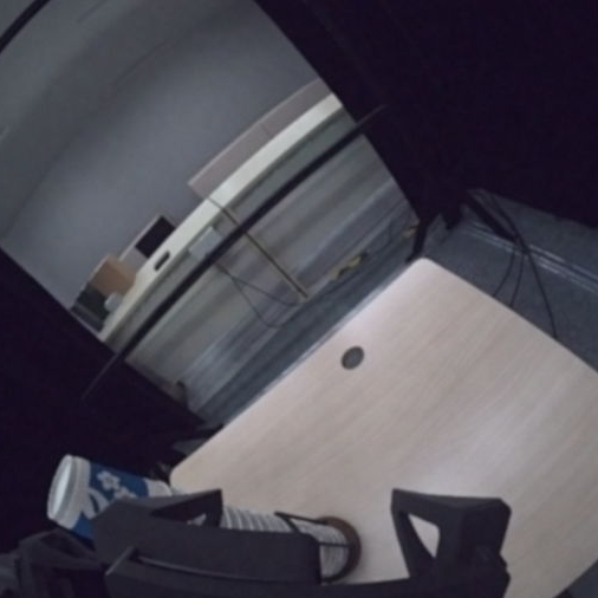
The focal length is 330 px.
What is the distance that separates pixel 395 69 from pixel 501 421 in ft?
5.026

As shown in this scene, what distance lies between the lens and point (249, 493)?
20.77 inches

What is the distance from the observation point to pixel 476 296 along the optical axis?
1.647 ft

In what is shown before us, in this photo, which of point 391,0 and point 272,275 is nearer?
point 391,0

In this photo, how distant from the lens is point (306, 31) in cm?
113.2

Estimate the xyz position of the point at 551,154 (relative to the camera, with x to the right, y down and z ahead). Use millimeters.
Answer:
(964, -571, 904)

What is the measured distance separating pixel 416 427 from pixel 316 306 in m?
1.442

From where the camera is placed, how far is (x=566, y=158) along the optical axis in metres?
0.856

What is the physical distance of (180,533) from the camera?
7.2cm

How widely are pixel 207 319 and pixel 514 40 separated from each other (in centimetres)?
189.4

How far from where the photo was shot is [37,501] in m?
0.924

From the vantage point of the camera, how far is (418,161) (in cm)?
133.8

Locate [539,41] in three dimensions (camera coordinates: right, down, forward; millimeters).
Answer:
(742, -820, 592)

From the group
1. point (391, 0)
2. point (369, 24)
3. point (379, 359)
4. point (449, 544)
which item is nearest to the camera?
point (449, 544)

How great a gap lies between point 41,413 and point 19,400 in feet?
0.511

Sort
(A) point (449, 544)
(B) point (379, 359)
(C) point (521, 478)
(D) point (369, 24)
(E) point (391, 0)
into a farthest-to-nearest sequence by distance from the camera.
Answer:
(D) point (369, 24) > (E) point (391, 0) > (B) point (379, 359) > (C) point (521, 478) > (A) point (449, 544)

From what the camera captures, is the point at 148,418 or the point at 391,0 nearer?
the point at 391,0

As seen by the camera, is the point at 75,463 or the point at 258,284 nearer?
the point at 75,463

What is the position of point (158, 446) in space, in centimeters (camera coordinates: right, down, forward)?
(-77.9, 80.4, 155.9)

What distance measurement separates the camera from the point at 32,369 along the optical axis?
3.803 ft

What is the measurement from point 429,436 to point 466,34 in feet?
4.240

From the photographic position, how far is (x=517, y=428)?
0.331 m

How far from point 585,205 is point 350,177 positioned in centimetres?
124.0
